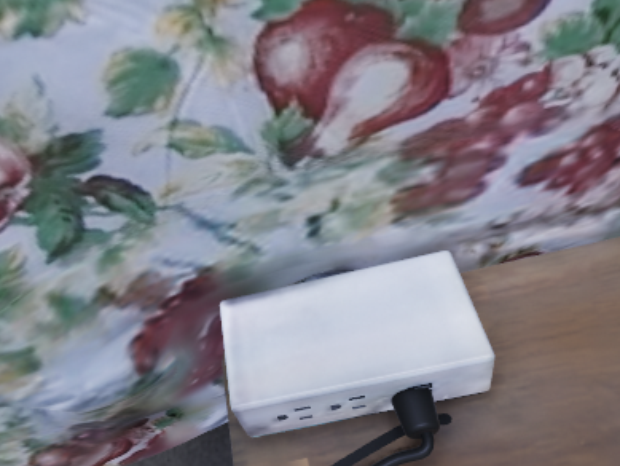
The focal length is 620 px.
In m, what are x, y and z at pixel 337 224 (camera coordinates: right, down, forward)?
(0.014, -0.006, 0.365)

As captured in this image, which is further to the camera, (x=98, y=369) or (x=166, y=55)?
(x=98, y=369)

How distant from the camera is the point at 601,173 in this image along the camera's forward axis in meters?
0.37

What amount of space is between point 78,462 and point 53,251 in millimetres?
307

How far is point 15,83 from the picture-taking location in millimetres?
235

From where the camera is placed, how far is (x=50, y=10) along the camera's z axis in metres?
0.21

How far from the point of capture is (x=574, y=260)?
16.36 inches

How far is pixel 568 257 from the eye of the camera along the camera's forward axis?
417 millimetres

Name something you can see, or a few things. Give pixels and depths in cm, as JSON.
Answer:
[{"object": "white box", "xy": [295, 366], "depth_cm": 34.7}]

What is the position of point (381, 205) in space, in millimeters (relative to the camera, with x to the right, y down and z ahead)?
(38, -16, 356)

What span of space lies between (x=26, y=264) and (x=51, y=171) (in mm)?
62

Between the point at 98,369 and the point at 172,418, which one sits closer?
the point at 98,369

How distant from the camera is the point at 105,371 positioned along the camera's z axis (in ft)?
1.28

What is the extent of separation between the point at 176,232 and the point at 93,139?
85 mm

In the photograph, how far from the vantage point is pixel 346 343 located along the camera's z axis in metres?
0.35

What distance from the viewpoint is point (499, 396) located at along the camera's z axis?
1.226 feet

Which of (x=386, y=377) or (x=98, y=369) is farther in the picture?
(x=98, y=369)

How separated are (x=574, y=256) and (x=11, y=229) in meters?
0.33
